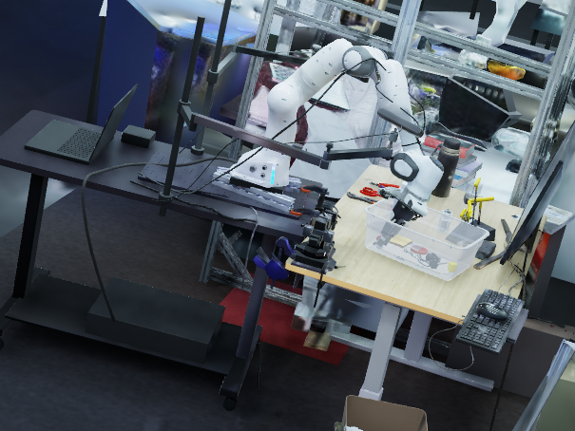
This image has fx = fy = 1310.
Q1. Tell me how far into the scene the black monitor at (547, 180) sits, measured from the camera. Reply in plain English.
A1. Approximately 4.37m.

Q2. Guess how far the spot at (136, 357) is from the lens. Reply in plain English.
A2. Maybe 5.17m.

Q3. Estimate how far from the lens the keyboard at (486, 338) is. Reply in plain English.
A3. Its depth is about 4.01m.

Q4. Depth to the clear container at (434, 248), please. Reply in plain English.
A4. Roughly 4.44m.

Q5. Tell me the distance from the viewpoint to the laptop at (54, 136). Reply in plain English.
A5. 4.95m, roughly.

